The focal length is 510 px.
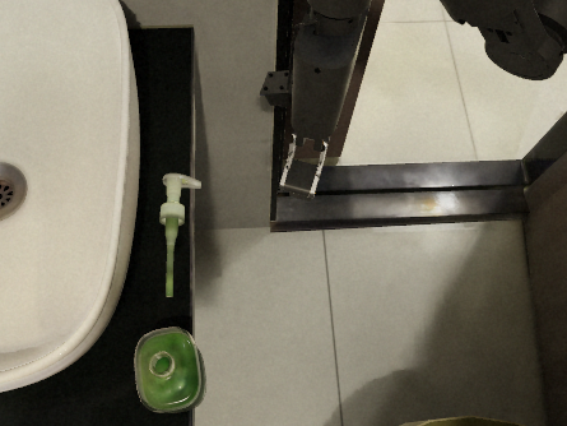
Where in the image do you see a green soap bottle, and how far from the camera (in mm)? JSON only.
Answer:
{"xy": [182, 380], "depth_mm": 431}

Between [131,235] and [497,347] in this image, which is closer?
[131,235]

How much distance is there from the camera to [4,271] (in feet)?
1.688

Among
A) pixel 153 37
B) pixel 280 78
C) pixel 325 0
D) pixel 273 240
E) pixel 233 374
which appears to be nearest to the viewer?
pixel 325 0

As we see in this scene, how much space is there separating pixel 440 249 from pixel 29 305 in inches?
43.60

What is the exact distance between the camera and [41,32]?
23.64 inches

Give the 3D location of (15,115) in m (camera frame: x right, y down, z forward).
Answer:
(-0.312, -0.114, 0.589)

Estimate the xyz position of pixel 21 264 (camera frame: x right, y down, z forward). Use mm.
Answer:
(-271, 53, 520)

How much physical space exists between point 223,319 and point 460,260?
64.2 centimetres

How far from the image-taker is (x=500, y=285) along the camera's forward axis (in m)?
1.341

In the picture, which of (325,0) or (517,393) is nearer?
(325,0)

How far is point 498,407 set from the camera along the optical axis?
47.92 inches

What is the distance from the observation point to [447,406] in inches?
47.78

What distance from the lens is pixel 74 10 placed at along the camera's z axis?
1.927ft

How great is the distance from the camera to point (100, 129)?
58.3 centimetres

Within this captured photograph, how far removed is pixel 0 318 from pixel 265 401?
83.1 centimetres

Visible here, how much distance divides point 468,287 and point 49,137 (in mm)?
1098

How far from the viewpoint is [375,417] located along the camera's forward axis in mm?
1197
